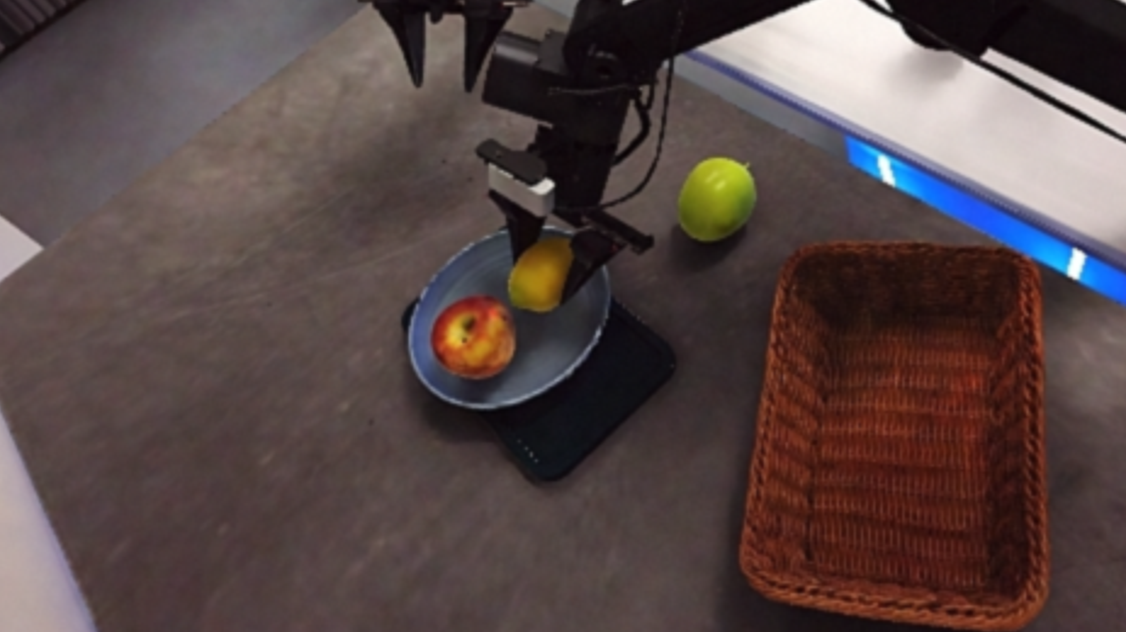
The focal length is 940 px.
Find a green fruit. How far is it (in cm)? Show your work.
Position in the image: (713, 188)
Edge pixels: (717, 158), (717, 240)
Apparent span = 240 - 158 = 82 px
True span ≈ 7.5 cm
Distance from the camera = focal length × true span / apparent span = 940 × 7.5 / 82 = 86.0 cm
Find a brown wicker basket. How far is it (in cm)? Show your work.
Position in the image: (986, 562)
Edge pixels: (759, 412), (1045, 446)
Apparent span = √((1045 - 759)² + (446 - 412)²) = 288 px
True span ≈ 19.8 cm
Distance from the camera = focal length × true span / apparent span = 940 × 19.8 / 288 = 64.6 cm
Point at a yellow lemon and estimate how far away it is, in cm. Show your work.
Position in the image: (543, 283)
Edge pixels: (529, 308), (550, 238)
Apparent span = √((550 - 529)² + (308 - 238)²) = 73 px
True span ≈ 6.5 cm
Distance from the camera = focal length × true span / apparent span = 940 × 6.5 / 73 = 83.7 cm
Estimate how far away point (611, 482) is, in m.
0.778
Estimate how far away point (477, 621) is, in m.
0.738
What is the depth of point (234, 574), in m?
0.826
